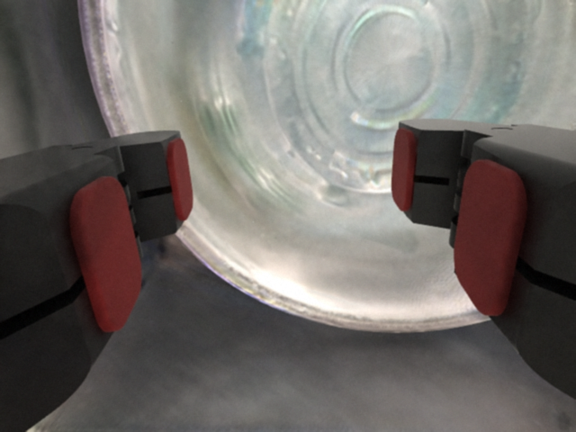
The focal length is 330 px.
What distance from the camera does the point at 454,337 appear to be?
1.060ft

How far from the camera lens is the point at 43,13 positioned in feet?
0.745

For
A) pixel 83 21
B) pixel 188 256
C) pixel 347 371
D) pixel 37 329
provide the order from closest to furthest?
pixel 37 329 < pixel 83 21 < pixel 347 371 < pixel 188 256

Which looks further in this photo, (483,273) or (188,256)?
(188,256)

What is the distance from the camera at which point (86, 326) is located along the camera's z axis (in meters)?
0.068

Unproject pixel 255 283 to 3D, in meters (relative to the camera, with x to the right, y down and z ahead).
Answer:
(-0.029, 0.059, 0.293)

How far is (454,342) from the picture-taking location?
1.041ft

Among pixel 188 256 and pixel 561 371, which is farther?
pixel 188 256

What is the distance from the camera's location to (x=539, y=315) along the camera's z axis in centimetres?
6.3

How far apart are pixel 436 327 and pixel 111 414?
0.274 metres

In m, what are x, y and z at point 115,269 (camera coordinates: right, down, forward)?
(-0.040, 0.013, 0.078)

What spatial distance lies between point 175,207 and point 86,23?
0.569 feet

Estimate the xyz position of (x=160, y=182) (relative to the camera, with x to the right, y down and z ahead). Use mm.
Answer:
(-50, -13, 130)

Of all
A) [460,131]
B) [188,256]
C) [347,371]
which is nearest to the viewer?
[460,131]

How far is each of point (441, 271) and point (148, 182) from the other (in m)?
0.308

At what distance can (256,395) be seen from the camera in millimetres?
257

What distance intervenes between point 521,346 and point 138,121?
0.269 metres

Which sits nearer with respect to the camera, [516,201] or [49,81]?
[516,201]

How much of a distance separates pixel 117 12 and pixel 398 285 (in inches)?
13.01

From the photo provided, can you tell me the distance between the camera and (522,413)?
0.250 meters

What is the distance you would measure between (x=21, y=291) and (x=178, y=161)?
3.59 inches

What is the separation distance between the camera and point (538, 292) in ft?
0.203

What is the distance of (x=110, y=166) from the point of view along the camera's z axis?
86mm
